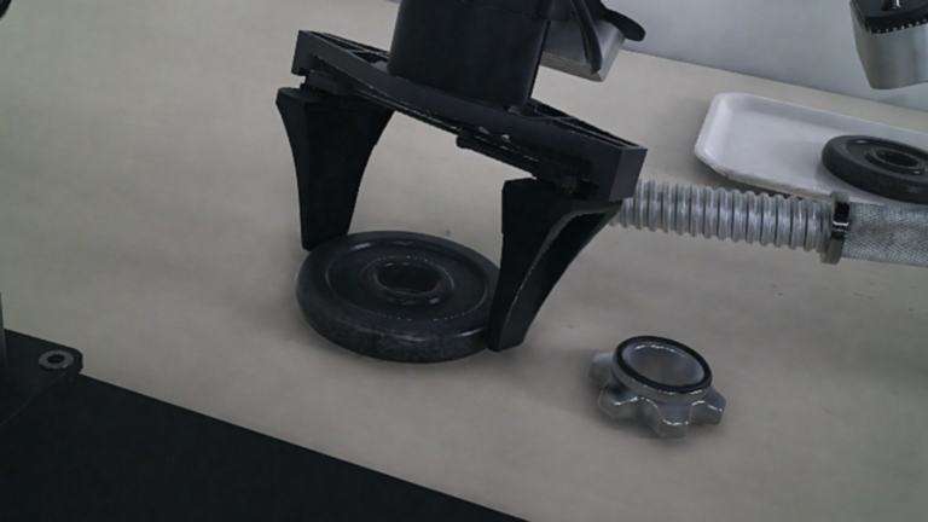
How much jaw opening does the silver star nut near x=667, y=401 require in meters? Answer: 0.052
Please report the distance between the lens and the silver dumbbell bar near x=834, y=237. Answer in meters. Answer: 0.404
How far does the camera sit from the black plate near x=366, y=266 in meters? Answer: 0.396
